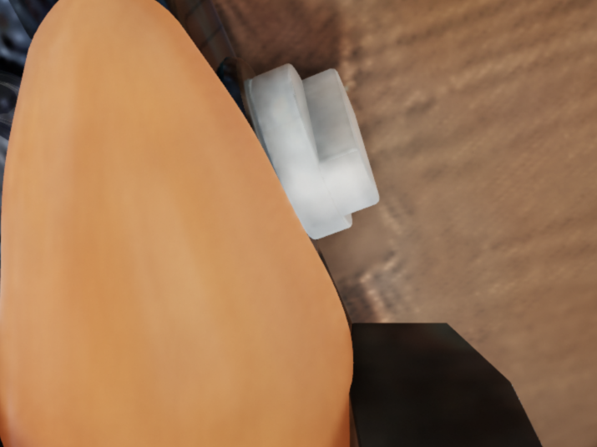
Prompt: Say how far the stove knob at column 324, row 124 is from the surface at column 204, row 174. Measure in centimeters. Tell me briefly.
Response: 7.0 cm

Prompt: If you measured from the camera, would the stove knob at column 324, row 124 or the surface at column 211, row 124 be closer? Tell me briefly.
Response: Looks like the surface at column 211, row 124.

Prompt: Which is closer to the camera if you compare the surface at column 429, row 184 and the surface at column 57, row 61? Tell me briefly.
Response: Should be the surface at column 57, row 61.

Prompt: How far are the surface at column 349, row 39 and the surface at column 211, row 124 from each other (centimeters)? Tell me briefly.
Response: About 8.7 cm.

Prompt: Depth to the surface at column 564, row 332, please. Measure in centimeters. Answer in a sentence.
Response: I'd estimate 18.1 cm.

Prompt: Estimate how far the surface at column 80, row 244 lies from the surface at column 429, row 184 in the physical scene. Measure in centimeters. Answer in a sentence.
Response: My estimate is 10.8 cm.

Prompt: What is the Euclidean distance between the surface at column 564, row 332 and the surface at column 57, row 61 (centimeters)? Tell me briefly.
Response: Just about 14.1 cm.

Prompt: How far back is the surface at column 349, row 39 relative to the surface at column 80, row 244, as seen by the camera (centimeters)? Tell me briefly.
Response: Around 8.6 cm, I think.

